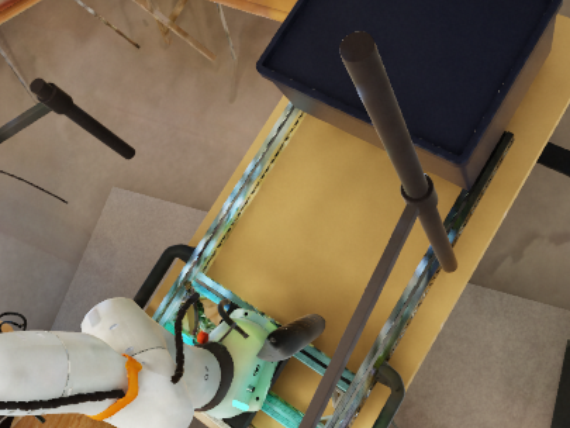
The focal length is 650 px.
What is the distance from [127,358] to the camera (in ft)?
3.24

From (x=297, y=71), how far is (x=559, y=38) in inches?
23.31

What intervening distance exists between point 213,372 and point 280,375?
23.4 centimetres

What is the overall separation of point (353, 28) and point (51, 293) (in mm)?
1878

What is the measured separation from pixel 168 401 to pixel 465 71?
2.577ft

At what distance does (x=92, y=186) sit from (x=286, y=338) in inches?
68.39

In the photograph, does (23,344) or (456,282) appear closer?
(23,344)

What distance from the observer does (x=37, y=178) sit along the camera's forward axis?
2.92m

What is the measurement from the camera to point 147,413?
0.99 meters

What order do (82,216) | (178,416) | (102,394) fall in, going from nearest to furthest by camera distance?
(102,394) → (178,416) → (82,216)

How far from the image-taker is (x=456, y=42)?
1.24 metres

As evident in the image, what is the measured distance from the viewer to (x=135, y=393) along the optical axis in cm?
95.8

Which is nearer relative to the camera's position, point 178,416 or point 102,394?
point 102,394

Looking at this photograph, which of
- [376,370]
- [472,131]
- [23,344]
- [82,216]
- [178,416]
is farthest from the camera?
[82,216]

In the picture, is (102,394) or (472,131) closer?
(102,394)

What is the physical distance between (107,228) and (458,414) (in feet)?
5.04

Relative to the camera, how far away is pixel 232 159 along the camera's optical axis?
261.4 cm

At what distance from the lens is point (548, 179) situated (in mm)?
2157

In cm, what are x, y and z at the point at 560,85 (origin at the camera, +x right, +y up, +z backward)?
(60.0, 28.0, -136.6)

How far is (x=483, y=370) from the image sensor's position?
6.682 feet

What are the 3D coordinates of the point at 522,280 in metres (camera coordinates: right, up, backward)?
(0.784, -0.219, -2.086)

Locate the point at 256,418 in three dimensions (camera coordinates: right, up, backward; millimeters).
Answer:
(-54, -430, -1390)

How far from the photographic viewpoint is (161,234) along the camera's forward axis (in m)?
2.61
